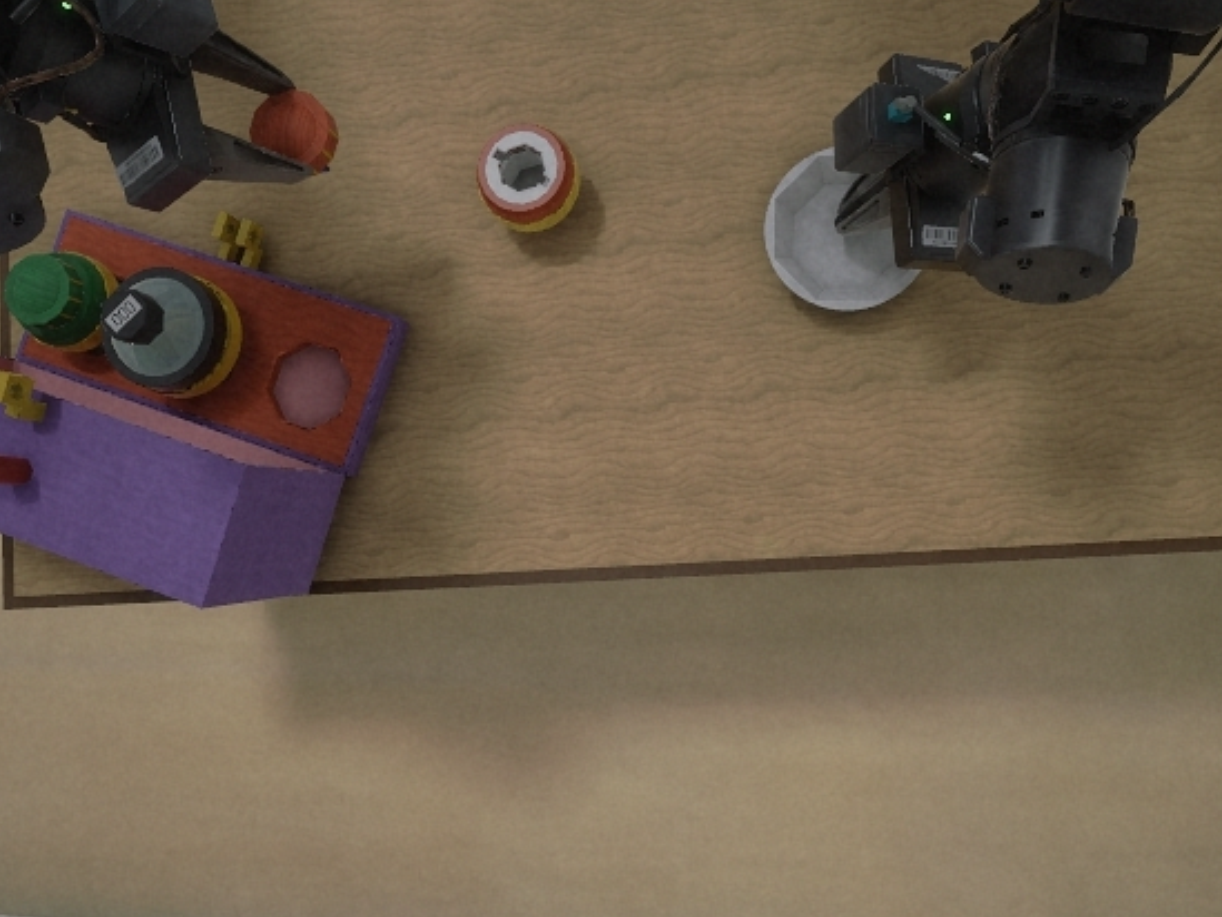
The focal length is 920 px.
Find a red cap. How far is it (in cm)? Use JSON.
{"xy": [281, 127], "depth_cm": 49.7}
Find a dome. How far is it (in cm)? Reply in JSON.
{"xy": [170, 326], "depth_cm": 56.2}
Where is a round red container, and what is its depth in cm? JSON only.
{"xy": [537, 159], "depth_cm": 59.7}
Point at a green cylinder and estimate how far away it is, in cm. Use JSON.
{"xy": [54, 301], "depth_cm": 57.9}
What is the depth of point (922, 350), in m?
0.582
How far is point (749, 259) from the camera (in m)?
0.597
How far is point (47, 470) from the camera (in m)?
0.511
